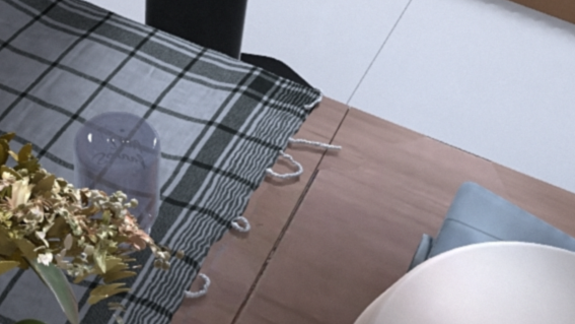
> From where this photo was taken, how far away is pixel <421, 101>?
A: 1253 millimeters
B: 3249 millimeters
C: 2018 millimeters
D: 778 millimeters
C
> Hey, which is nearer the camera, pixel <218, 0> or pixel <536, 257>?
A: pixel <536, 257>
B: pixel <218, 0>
A
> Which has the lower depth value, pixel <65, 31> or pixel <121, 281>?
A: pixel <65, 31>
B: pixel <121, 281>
B
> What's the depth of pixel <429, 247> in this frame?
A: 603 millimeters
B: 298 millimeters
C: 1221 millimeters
A
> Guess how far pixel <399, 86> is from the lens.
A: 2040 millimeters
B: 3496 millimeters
A
